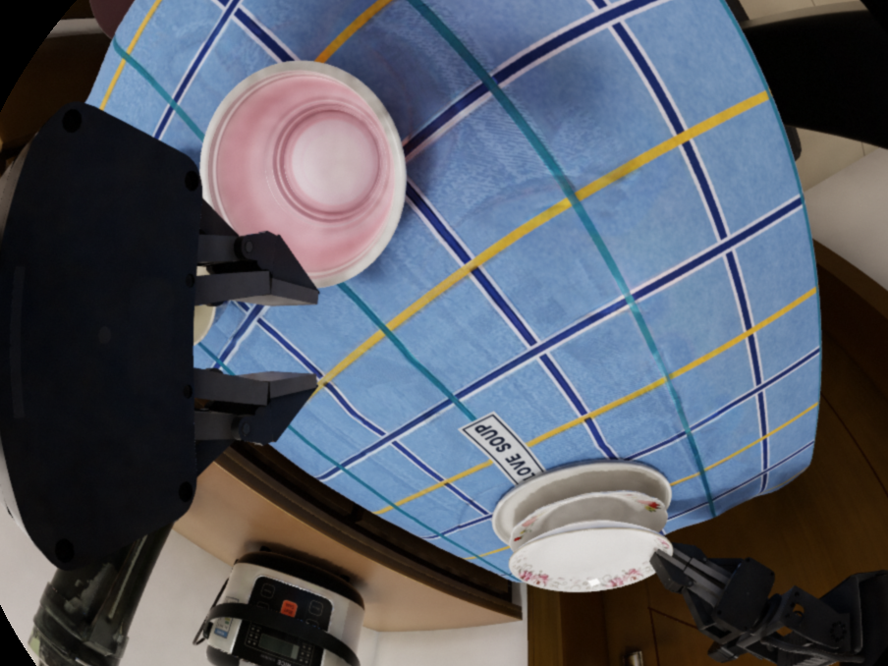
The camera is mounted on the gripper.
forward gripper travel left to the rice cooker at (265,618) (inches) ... 5.4
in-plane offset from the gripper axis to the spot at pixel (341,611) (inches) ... left: 4.5, down: 13.9
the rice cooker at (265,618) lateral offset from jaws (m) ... left: 0.178
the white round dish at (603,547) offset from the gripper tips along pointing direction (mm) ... 216
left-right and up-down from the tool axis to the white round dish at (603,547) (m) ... right: 0.208, down: 0.227
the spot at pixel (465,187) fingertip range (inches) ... 5.0
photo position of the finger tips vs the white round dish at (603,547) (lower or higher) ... higher
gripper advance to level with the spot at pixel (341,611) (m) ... 0.221
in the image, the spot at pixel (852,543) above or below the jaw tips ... below
